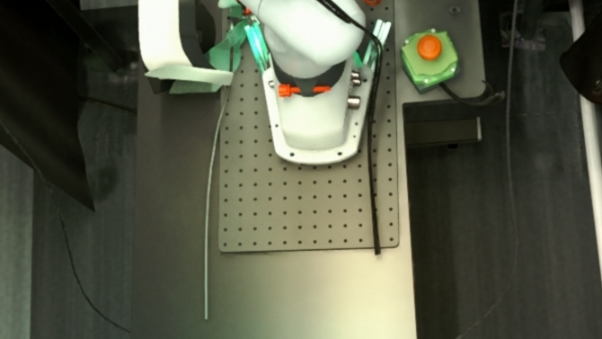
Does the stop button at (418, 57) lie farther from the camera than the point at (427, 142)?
No.

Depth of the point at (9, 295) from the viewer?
It's 8.8 ft away.

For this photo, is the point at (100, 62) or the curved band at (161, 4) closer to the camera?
The nearer one is the curved band at (161, 4).

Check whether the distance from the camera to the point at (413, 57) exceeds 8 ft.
No.

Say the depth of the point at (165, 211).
Estimated at 5.9 ft.

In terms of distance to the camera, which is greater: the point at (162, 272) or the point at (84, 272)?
The more distant is the point at (84, 272).

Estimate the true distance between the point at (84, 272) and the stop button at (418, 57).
approx 4.2 ft

